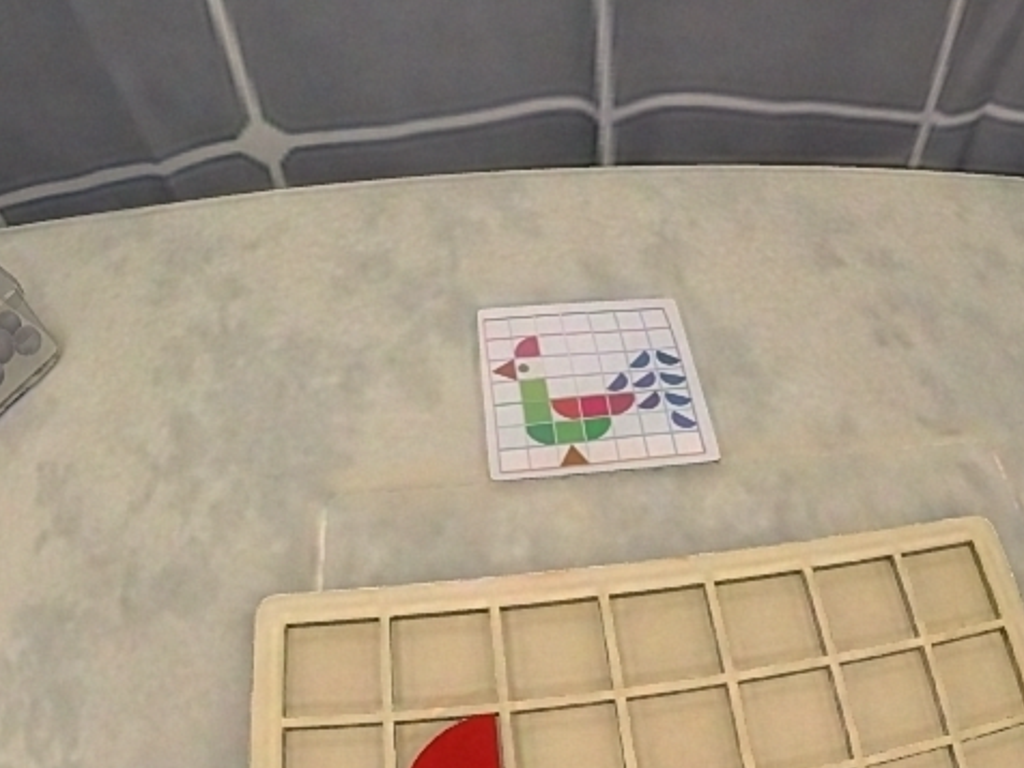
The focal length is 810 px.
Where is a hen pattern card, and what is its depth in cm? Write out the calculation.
Pixel: (566, 414)
Edge pixels: (484, 396), (696, 377)
Size in pixels = sqrt((696 - 484)**2 + (396 - 377)**2) = 213 px
True size ~ 7.0 cm
Depth = focal length * true size / size in pixels = 810 * 7.0 / 213 = 26.6 cm
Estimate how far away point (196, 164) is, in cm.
34.3
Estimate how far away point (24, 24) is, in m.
0.261
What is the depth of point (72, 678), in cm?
20.1
